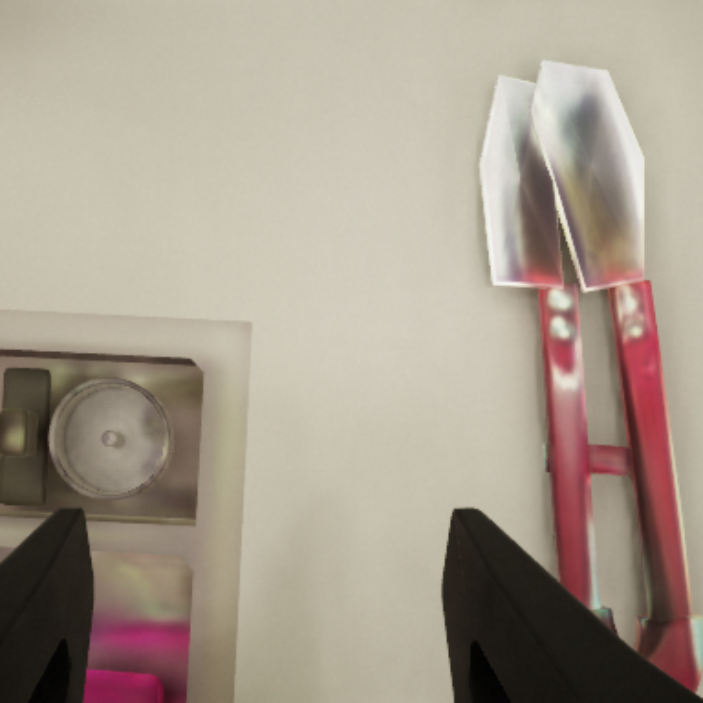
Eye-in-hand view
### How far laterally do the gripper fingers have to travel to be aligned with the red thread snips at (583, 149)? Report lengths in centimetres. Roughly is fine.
5 centimetres right.

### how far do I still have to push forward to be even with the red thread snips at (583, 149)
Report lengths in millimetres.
Around 73 millimetres.

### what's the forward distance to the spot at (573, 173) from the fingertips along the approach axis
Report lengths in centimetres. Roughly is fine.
Around 7 centimetres.

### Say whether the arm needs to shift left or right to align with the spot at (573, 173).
Right.

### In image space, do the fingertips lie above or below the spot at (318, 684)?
Above.

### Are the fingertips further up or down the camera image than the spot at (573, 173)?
Down.

